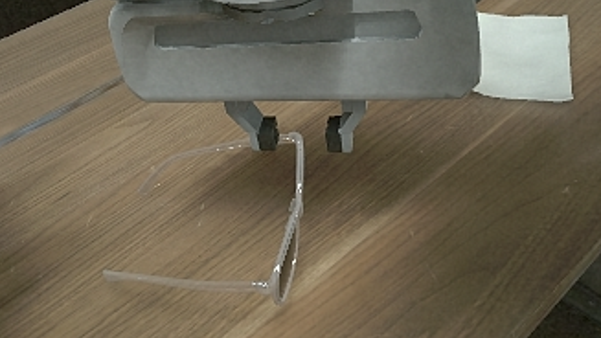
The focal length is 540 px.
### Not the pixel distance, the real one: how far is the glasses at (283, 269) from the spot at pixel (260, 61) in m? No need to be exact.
Approximately 0.13 metres.

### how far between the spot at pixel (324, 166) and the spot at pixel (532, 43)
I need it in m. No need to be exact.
Approximately 0.26 metres.

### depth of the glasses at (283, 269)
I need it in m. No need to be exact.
Approximately 0.35 metres.

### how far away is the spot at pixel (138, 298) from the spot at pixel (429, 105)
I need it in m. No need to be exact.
Approximately 0.30 metres.

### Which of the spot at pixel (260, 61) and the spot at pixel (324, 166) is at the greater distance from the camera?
The spot at pixel (324, 166).

